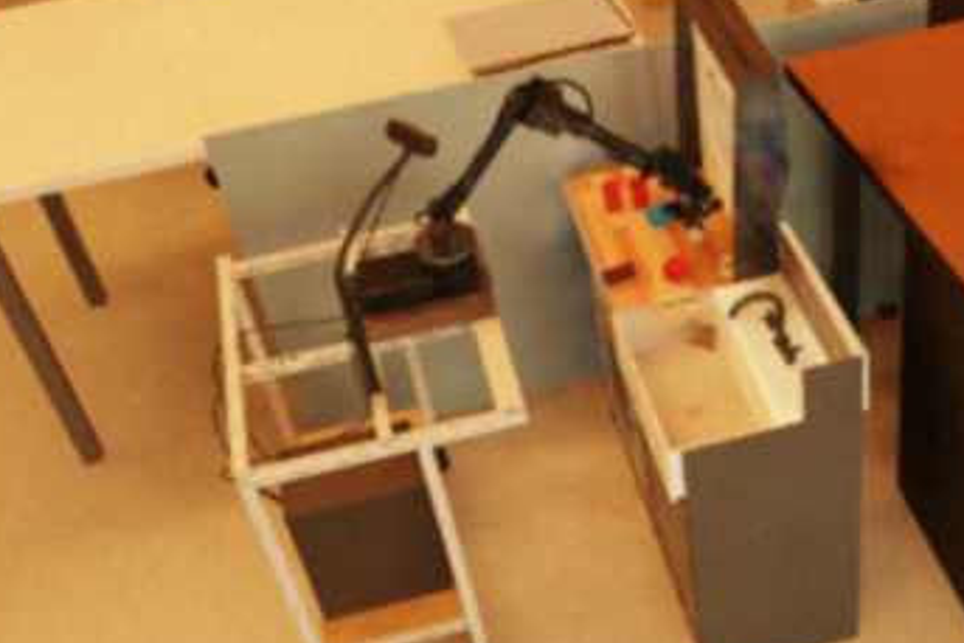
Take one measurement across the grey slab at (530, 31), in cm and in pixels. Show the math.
Real span: about 30.5 cm
Opposite edges: (458, 48), (620, 12)
Span in pixels = sqrt((620 - 458)^2 + (48 - 12)^2) = 166 px
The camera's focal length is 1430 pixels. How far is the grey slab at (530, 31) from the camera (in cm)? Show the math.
Distance = focal length * real span / span in pixels = 1430 * 30.5 / 166 = 262.7 cm
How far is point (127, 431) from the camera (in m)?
3.035
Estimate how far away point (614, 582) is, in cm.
260.9
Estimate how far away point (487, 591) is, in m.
2.625
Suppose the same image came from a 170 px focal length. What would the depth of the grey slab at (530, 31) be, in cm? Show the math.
Distance = focal length * real span / span in pixels = 170 * 30.5 / 166 = 31.2 cm
